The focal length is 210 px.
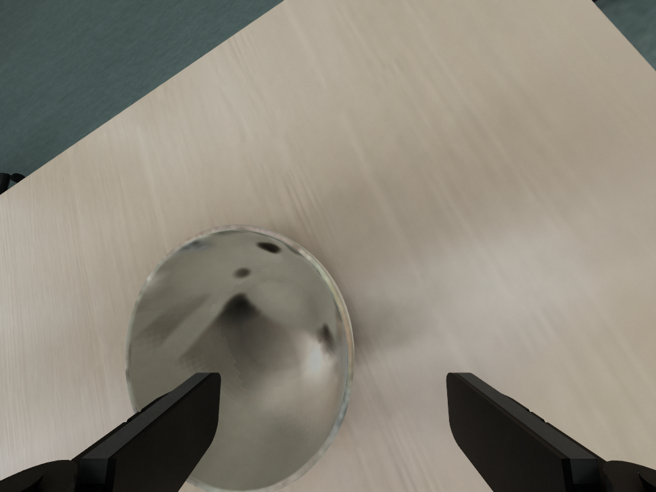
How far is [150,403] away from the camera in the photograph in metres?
0.06

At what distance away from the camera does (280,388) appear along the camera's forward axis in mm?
130

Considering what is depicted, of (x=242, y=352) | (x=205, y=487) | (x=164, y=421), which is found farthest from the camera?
(x=242, y=352)

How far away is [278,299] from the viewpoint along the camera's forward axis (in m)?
0.15

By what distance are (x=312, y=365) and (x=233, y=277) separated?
0.256 ft

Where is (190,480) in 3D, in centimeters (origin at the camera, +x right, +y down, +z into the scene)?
(-6.0, 10.2, 9.0)

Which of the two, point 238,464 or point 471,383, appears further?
point 238,464

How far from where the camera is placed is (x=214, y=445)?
0.10 metres

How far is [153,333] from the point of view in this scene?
11.6 cm

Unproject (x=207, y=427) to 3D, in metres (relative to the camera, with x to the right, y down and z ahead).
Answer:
(-0.038, 0.058, 0.066)

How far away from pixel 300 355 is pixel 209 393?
3.08 inches

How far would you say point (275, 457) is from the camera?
96mm

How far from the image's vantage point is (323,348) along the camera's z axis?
0.13 metres

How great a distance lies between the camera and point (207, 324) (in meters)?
0.14

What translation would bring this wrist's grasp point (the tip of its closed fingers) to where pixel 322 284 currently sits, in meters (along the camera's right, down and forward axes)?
(-0.005, -0.033, 0.044)

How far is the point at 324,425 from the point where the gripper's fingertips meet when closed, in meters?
0.03

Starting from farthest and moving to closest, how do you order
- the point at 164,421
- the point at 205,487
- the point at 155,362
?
the point at 155,362 → the point at 205,487 → the point at 164,421

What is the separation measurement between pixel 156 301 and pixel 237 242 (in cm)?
5.5

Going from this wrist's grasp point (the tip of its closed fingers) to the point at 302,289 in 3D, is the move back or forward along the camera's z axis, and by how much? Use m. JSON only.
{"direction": "forward", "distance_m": 0.066}

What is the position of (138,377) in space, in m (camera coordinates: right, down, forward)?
(-0.097, 0.068, 0.106)

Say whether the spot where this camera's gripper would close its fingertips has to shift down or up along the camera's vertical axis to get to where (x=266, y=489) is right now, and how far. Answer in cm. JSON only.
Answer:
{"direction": "down", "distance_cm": 4.2}

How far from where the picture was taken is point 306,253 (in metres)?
0.09

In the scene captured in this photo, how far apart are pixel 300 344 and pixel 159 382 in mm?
78

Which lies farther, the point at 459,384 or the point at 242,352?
the point at 242,352

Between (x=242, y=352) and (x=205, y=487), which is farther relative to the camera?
(x=242, y=352)

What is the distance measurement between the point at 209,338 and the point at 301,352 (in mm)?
63
